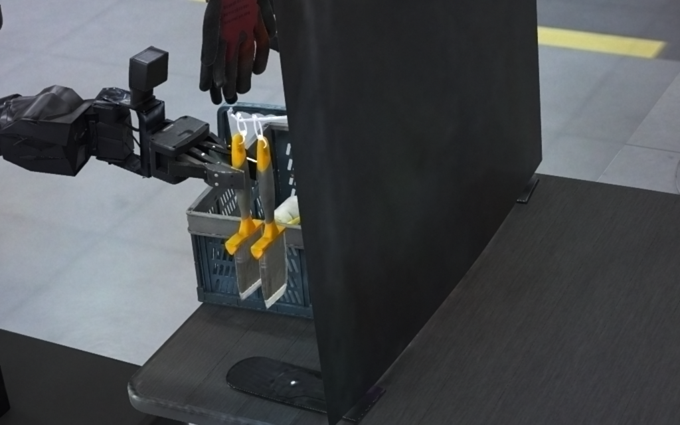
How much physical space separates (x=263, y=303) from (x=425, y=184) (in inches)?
12.39

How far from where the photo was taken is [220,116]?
7.413ft

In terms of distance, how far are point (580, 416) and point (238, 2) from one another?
2.220 feet

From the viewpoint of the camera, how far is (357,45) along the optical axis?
185.5 centimetres

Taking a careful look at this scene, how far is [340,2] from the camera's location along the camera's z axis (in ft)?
5.910

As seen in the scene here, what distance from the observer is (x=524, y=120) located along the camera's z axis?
2431mm

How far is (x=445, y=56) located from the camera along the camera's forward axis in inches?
82.13

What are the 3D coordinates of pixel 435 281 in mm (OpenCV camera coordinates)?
(135, 98, 2169)

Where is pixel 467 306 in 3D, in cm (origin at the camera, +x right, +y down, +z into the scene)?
(18.3, 13.4, 219.6)

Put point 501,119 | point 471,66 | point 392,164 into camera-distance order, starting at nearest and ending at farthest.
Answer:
point 392,164
point 471,66
point 501,119

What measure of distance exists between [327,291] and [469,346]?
0.298 metres

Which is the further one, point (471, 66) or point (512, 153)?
point (512, 153)

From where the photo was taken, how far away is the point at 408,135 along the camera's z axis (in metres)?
2.018

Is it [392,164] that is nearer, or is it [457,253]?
[392,164]

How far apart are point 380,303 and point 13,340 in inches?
52.79

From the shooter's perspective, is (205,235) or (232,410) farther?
(205,235)

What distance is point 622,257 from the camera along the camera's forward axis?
227.3 centimetres

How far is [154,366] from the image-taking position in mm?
2134

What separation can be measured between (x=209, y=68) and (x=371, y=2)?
214mm

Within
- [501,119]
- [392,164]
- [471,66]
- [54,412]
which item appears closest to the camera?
[392,164]

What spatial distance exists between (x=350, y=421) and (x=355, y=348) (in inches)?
3.73

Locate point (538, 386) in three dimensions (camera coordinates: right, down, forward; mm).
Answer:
(261, 228, 2018)

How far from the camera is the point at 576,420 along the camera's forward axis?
1.948m
